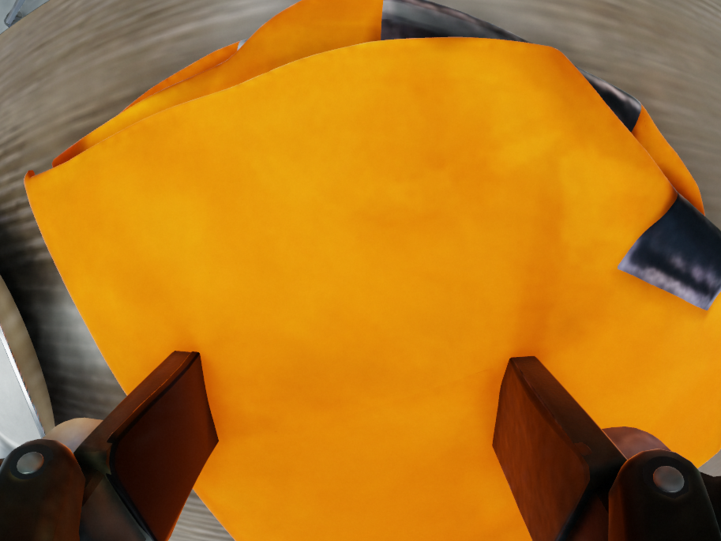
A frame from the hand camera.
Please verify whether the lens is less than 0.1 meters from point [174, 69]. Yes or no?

yes

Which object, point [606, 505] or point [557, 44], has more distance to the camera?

point [557, 44]

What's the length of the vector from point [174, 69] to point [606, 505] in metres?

roughly 0.109 meters

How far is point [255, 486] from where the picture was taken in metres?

roughly 0.071 meters

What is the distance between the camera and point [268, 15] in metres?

roughly 0.064 meters

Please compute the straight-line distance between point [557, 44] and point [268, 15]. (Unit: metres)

roughly 0.066 meters

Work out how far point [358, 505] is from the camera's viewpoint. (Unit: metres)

roughly 0.071 meters

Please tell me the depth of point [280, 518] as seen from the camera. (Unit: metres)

roughly 0.073 meters

